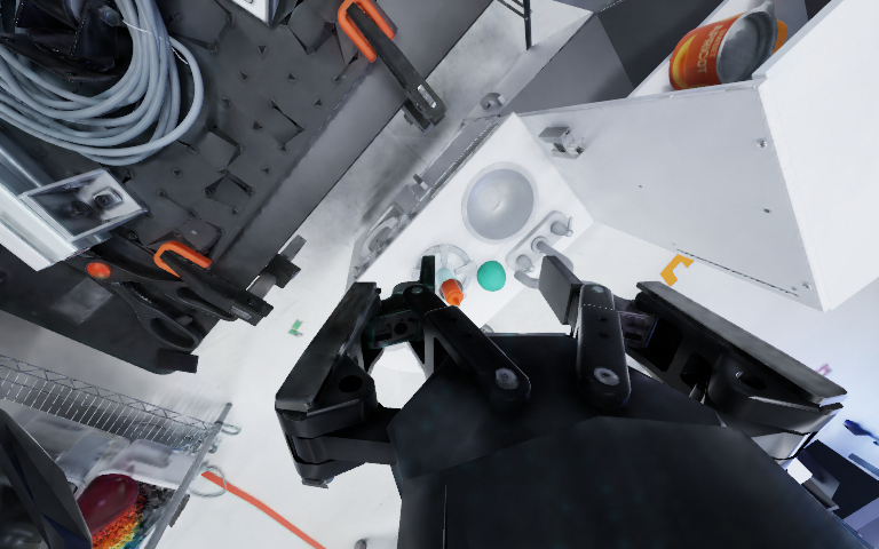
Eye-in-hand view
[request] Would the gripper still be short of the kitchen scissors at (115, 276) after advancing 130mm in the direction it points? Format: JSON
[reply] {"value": false}
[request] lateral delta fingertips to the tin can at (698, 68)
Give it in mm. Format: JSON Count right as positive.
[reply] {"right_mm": 250}
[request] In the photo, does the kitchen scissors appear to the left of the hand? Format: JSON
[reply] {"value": true}
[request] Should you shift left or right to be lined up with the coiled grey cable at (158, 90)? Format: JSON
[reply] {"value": "left"}
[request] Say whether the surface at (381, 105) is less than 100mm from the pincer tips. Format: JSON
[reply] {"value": false}
